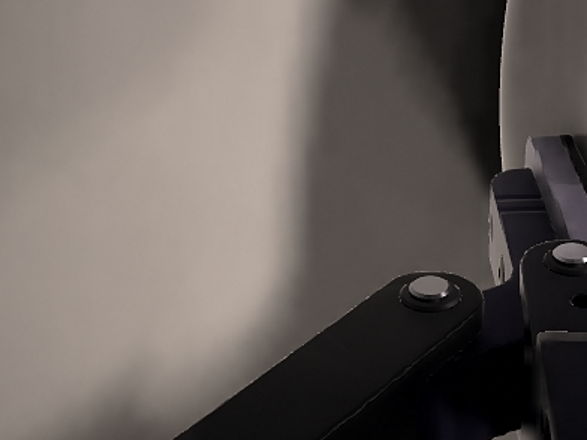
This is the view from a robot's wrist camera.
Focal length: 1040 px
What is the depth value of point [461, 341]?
~0.116 meters
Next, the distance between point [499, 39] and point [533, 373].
~0.118 meters
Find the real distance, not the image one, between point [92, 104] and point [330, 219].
~0.056 meters
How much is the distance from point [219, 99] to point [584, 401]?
~0.072 meters
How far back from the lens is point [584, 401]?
~0.093 meters
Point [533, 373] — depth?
~0.109 meters
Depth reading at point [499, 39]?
~0.212 meters
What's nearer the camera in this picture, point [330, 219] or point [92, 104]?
Point [92, 104]
